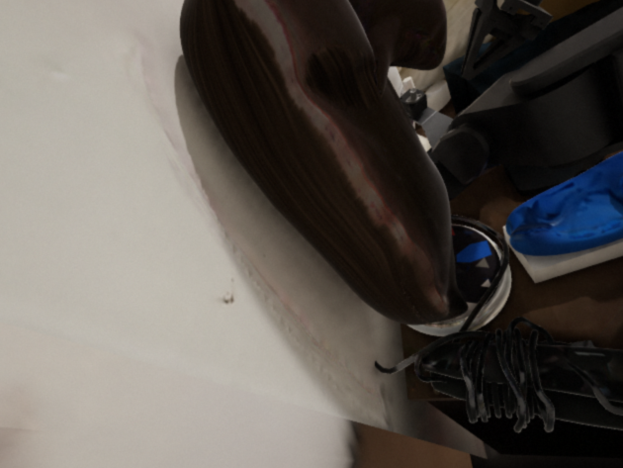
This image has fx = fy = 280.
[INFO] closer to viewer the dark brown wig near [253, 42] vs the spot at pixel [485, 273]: The dark brown wig near [253, 42].
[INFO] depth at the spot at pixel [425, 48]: 18.7cm.
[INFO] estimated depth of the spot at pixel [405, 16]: 17.3cm.
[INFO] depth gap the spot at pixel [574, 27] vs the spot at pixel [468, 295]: 7.4cm.
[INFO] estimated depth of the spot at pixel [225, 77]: 15.5cm.
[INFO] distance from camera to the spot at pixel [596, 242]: 23.8cm.
